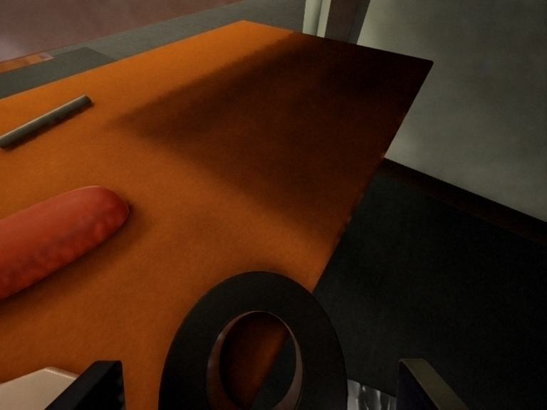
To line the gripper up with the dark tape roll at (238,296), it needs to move 1 cm to the left.
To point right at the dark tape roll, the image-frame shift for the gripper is up.
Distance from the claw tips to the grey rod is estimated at 27 cm.
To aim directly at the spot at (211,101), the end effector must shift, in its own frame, up.
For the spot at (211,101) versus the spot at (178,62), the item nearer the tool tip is the spot at (211,101).
